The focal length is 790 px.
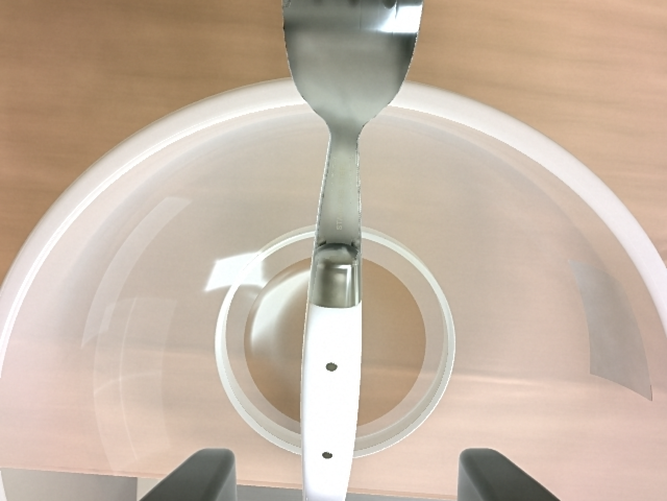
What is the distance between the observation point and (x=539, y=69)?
0.786ft

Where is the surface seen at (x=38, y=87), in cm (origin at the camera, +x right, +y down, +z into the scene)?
(-9.0, -5.0, 23.9)

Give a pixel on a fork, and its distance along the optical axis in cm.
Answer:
(357, 79), 15.0 cm

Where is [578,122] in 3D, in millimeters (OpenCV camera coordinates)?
(76, -39, 243)

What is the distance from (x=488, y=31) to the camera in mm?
237

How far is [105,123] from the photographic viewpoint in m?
0.242

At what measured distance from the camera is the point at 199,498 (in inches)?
4.91

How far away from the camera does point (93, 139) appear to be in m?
0.242

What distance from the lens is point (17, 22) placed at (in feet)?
0.774

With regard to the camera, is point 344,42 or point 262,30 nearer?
point 344,42

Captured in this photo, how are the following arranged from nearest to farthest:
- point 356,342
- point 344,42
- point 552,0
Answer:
point 344,42 < point 356,342 < point 552,0

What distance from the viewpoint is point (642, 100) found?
0.242 meters

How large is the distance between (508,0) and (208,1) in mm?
90

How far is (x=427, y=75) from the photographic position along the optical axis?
24.0cm

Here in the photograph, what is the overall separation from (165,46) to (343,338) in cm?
10.9

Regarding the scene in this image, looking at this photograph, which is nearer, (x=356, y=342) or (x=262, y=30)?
(x=356, y=342)

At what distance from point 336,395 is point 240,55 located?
0.106 m

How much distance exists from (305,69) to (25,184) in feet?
0.437
